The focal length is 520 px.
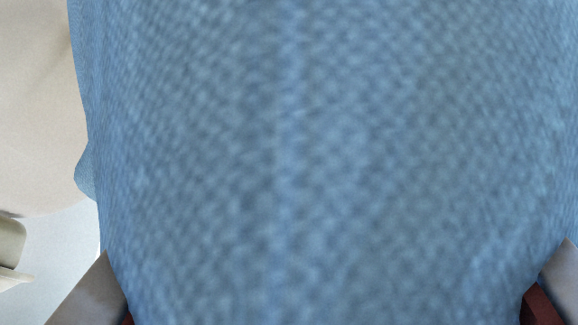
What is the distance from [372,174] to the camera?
0.134ft

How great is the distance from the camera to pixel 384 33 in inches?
1.90

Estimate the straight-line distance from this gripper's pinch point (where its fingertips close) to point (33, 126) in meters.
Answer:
0.47

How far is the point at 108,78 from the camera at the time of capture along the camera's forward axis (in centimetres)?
6.3

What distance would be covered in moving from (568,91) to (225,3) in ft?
0.12

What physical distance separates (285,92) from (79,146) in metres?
0.54

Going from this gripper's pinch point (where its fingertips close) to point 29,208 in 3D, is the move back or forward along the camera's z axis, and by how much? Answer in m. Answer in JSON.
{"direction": "forward", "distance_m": 0.509}

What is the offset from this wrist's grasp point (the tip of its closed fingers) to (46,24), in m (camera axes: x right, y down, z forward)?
(-0.206, -0.123, 0.355)

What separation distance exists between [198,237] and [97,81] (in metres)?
0.04

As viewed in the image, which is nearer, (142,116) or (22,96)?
(142,116)

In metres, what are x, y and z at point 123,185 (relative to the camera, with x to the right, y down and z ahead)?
(-0.017, 0.002, 0.052)

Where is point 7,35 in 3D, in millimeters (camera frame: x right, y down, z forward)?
(-218, -98, 403)

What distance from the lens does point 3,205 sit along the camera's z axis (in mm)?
556

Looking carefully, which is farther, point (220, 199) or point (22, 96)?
point (22, 96)

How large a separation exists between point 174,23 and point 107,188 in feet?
0.06

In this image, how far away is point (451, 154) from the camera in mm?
44

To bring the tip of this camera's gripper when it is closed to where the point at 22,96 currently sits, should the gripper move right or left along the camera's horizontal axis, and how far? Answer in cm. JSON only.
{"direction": "left", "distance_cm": 23.7}

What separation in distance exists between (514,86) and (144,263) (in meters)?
0.04

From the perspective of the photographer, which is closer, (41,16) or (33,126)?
(41,16)

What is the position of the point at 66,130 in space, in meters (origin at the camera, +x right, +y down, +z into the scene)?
(-0.219, -0.032, 0.510)

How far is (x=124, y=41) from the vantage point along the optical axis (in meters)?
0.06

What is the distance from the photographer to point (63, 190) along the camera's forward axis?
575 millimetres

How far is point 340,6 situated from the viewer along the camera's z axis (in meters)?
0.05

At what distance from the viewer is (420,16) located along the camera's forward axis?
0.05 meters

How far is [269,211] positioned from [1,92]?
46.1 centimetres

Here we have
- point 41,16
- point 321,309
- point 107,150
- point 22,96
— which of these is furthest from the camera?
point 22,96

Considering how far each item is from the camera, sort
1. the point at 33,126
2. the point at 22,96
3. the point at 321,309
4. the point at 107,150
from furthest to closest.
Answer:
the point at 33,126 → the point at 22,96 → the point at 107,150 → the point at 321,309
